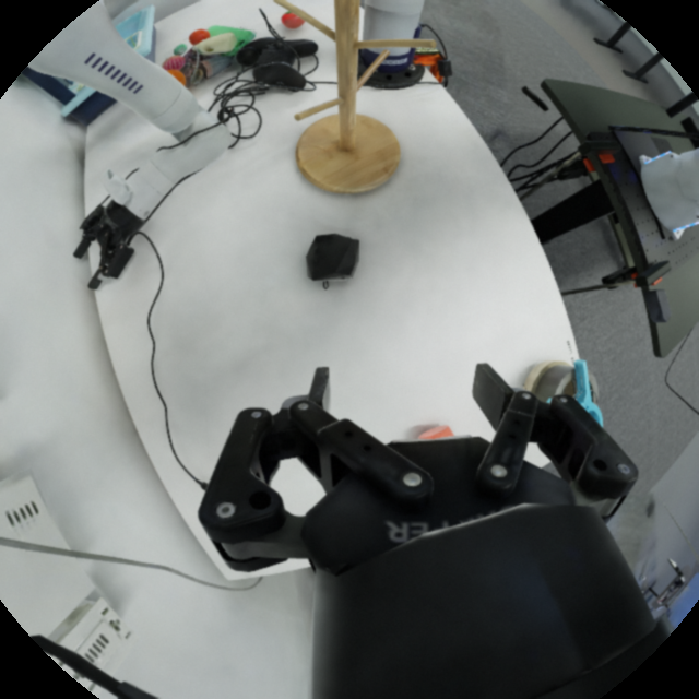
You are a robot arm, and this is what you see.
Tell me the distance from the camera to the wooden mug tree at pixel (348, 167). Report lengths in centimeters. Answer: 38.6 cm
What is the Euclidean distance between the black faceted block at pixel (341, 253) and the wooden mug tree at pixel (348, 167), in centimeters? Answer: 15.8 cm
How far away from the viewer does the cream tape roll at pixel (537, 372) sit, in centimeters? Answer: 39.0 cm
